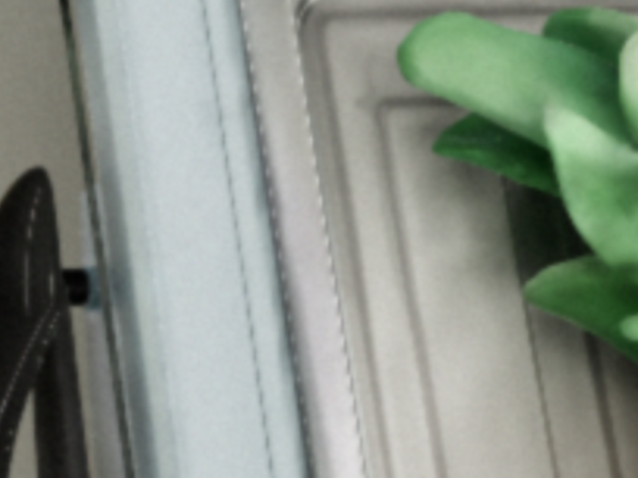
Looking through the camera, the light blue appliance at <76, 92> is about 30.2 cm away.
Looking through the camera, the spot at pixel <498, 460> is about 31.6 cm away.
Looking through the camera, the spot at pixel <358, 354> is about 30.9 cm away.
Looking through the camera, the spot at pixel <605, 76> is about 29.8 cm away.
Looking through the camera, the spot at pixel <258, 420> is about 28.8 cm away.
